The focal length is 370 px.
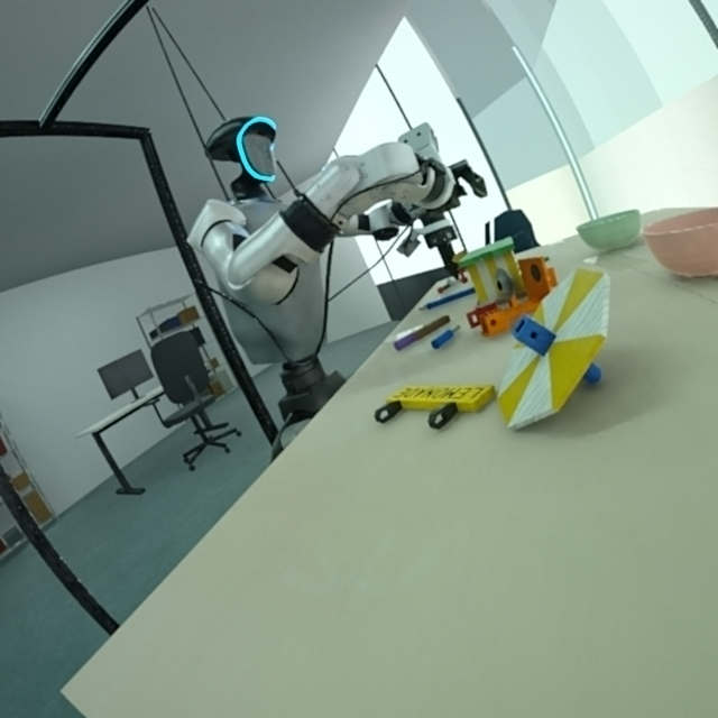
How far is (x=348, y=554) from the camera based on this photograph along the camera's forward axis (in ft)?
0.528

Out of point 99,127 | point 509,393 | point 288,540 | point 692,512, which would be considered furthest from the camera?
point 99,127

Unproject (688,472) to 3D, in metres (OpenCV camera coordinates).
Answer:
(0.132, 0.046, 0.103)

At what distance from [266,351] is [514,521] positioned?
0.563m

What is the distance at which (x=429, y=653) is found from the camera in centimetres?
9.4

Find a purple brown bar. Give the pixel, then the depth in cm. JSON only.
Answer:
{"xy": [407, 338], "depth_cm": 50.3}

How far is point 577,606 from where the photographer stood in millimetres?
85

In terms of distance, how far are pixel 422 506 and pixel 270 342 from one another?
19.54 inches

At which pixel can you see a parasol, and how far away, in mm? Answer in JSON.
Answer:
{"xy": [569, 328], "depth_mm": 183}

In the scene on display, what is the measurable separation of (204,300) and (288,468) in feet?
3.688

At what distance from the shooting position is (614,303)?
311 mm

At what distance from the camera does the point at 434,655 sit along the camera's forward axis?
92 millimetres

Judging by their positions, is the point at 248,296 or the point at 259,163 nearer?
the point at 248,296

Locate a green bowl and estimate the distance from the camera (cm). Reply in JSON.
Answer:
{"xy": [611, 236], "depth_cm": 49.5}

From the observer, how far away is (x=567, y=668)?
6.7 cm

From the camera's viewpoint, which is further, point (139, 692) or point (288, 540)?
point (288, 540)

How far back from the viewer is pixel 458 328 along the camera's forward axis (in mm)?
459

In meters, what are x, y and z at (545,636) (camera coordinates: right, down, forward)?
(0.057, 0.084, 0.081)

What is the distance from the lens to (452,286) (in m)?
0.915

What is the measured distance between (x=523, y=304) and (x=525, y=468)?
0.267m

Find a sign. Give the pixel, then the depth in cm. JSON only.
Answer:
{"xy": [431, 395], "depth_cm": 28.6}
